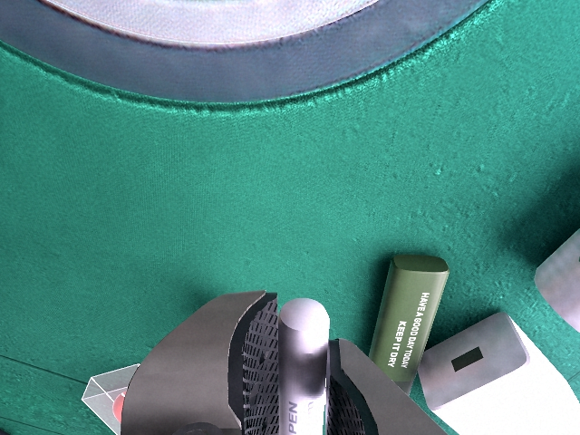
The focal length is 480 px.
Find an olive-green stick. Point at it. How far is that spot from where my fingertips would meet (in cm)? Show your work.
Where the fingertips would meet: pixel (301, 350), depth ≈ 12.7 cm
Olive-green stick: pixel (402, 302), depth ≈ 19.3 cm
Forward = object depth − fingertip depth = 19.3 − 12.7 = 6.6 cm
Right of the fingertips ≈ 4.3 cm
Down from the fingertips ≈ -0.1 cm
Total distance = √(forward² + right² + down²) = √(6.6² + 4.3² + (-0.1)²) = 7.9 cm
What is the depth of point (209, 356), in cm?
8.0
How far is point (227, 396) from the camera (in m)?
0.078
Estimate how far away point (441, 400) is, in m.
0.201
